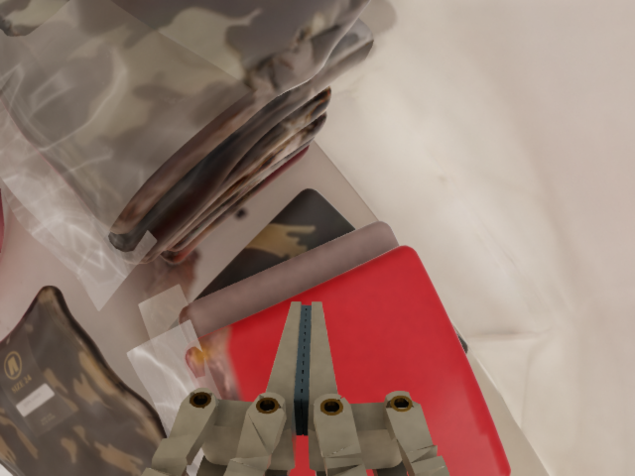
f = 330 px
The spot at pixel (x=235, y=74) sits 11 cm from the gripper's fingertips.
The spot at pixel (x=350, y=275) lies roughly 9 cm from the fingertips.
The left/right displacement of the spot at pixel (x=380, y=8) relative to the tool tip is 5 cm right.
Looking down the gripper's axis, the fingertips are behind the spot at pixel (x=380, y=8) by 10 cm.
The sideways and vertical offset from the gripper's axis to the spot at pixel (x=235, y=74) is 3 cm left and 11 cm up.
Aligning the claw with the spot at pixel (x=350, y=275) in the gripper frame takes 3 cm right and 2 cm down.
